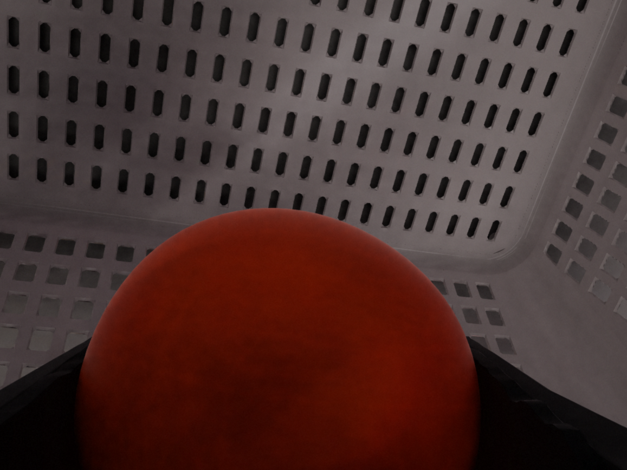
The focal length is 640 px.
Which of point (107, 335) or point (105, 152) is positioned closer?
point (107, 335)

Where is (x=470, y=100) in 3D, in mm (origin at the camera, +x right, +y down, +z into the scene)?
(61, -53, 252)

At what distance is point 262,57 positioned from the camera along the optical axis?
0.225 m

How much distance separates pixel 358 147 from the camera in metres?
0.248

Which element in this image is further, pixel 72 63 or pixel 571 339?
pixel 571 339

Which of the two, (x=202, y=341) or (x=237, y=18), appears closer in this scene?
(x=202, y=341)

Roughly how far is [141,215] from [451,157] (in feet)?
0.413

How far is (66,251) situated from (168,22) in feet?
0.330

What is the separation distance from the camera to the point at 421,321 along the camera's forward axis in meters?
0.105

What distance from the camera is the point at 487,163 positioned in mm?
259

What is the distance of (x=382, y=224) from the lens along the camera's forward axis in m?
0.266

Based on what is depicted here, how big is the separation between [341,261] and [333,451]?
0.102ft

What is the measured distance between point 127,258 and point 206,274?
0.170 m

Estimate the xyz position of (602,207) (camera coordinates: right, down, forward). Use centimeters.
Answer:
(10.9, -1.0, 24.3)

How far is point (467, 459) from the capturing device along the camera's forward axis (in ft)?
0.352

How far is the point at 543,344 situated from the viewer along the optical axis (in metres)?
0.252

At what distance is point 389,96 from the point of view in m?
0.239

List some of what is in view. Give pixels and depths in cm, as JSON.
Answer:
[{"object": "white plastic basket", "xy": [536, 303], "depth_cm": 26.4}]
